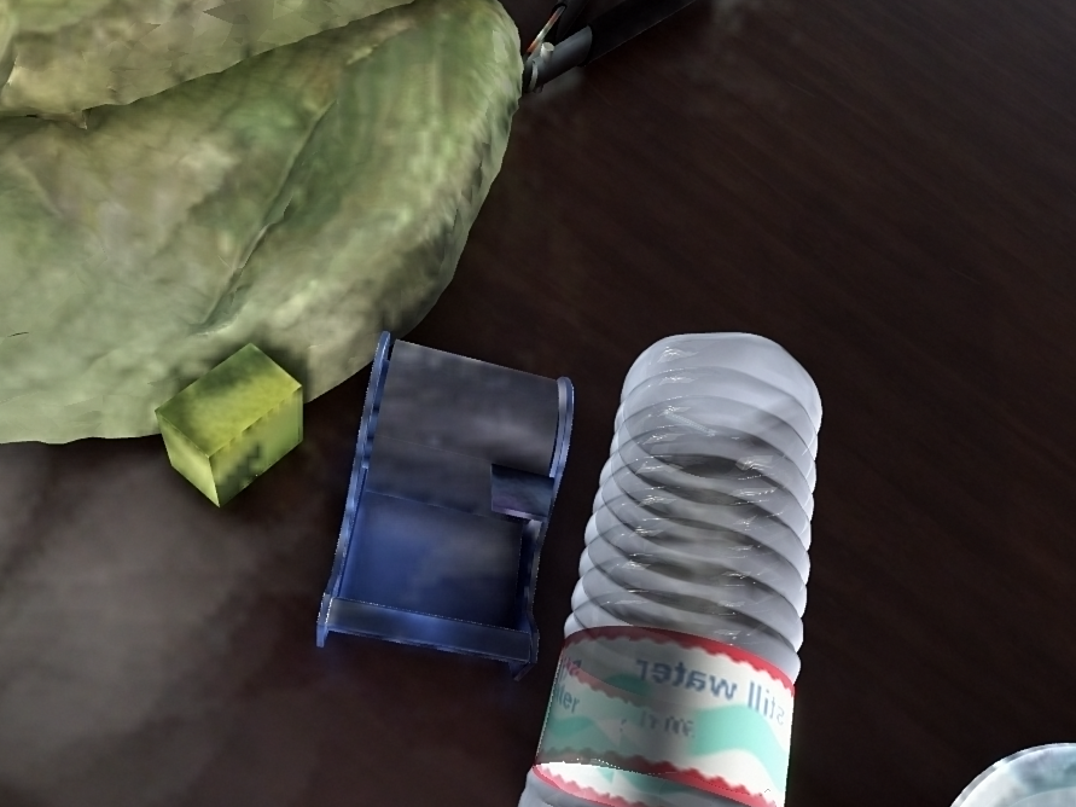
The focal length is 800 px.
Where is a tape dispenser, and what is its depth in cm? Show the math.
Pixel: (401, 551)
Opposite edges: (426, 647), (475, 358)
Apparent span = √((475 - 426)² + (647 - 358)²) = 293 px
Actual span ≈ 8.0 cm
Distance = focal length · actual span / apparent span = 800 · 8.0 / 293 = 21.8 cm
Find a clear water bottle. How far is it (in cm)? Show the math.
Pixel: (720, 565)
Opposite edges: (554, 679), (793, 697)
Apparent span = √((793 - 554)² + (697 - 679)²) = 240 px
Actual span ≈ 5.9 cm
Distance = focal length · actual span / apparent span = 800 · 5.9 / 240 = 19.7 cm
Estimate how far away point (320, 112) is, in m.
0.269
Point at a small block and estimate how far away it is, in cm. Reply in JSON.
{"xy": [266, 411], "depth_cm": 21.4}
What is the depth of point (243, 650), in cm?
21.8
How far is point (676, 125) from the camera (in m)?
0.364
